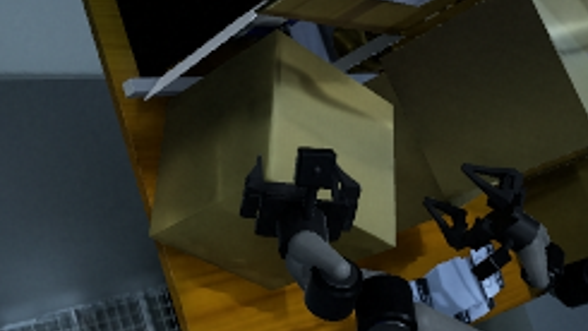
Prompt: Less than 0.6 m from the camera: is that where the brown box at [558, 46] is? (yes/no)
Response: No

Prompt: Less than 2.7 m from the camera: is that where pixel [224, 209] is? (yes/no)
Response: Yes

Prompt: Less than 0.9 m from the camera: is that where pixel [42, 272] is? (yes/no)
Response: No

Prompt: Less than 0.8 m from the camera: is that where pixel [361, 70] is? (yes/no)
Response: No

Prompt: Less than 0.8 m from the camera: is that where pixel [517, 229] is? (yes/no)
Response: No

